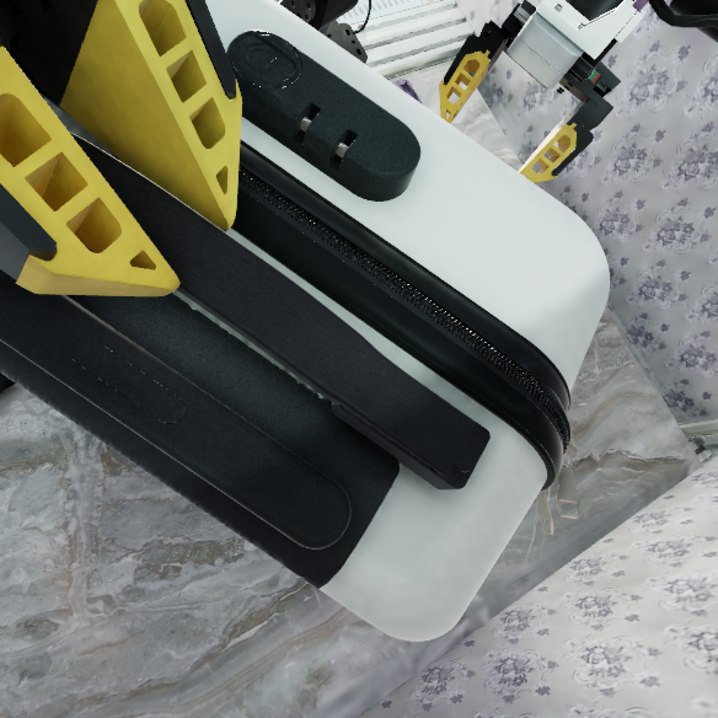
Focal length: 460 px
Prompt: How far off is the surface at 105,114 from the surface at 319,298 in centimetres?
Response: 8.5

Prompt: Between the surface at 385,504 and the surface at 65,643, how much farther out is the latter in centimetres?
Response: 27.3

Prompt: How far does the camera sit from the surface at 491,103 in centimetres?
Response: 84.9

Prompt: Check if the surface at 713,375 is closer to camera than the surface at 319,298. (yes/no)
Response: no

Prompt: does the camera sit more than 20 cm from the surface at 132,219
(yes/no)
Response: no

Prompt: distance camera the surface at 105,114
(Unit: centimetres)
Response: 13.5

